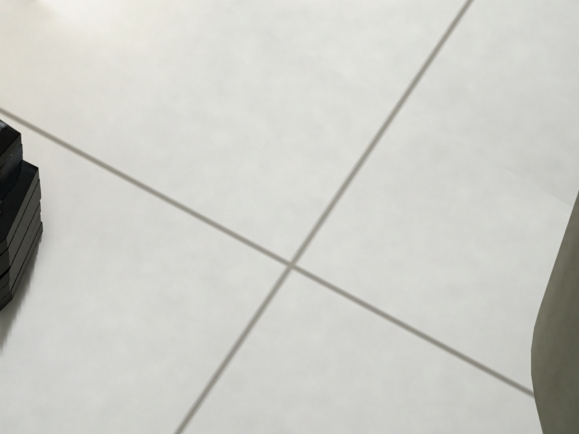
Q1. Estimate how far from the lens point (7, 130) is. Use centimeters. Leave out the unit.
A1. 109.2

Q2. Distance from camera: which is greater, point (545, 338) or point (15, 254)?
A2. point (15, 254)

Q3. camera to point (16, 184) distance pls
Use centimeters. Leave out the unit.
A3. 110.6

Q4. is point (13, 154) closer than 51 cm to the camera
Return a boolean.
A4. False

